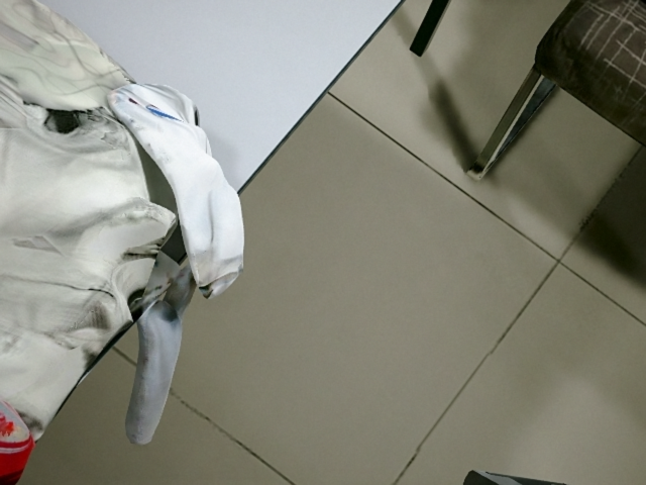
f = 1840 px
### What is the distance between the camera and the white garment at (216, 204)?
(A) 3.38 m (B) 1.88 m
B

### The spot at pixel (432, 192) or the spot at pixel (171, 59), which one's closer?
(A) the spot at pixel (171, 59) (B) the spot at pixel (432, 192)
A

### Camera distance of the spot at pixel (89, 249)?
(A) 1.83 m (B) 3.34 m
A

